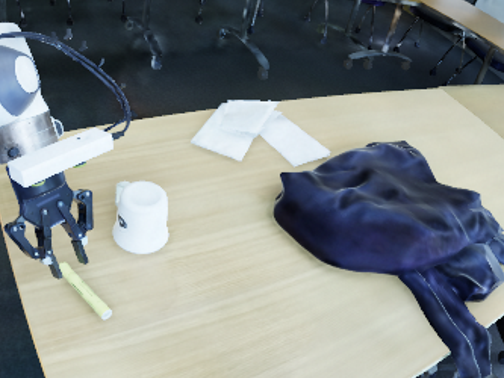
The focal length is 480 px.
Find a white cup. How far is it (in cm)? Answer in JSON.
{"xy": [141, 203], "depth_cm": 74.0}
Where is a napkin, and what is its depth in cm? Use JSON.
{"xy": [217, 136], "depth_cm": 104.5}
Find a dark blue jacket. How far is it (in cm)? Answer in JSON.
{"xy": [341, 204], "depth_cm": 84.5}
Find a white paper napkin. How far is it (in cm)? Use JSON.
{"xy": [285, 135], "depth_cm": 110.1}
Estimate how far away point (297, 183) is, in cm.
88.3
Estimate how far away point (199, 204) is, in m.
0.890
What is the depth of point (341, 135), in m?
1.158
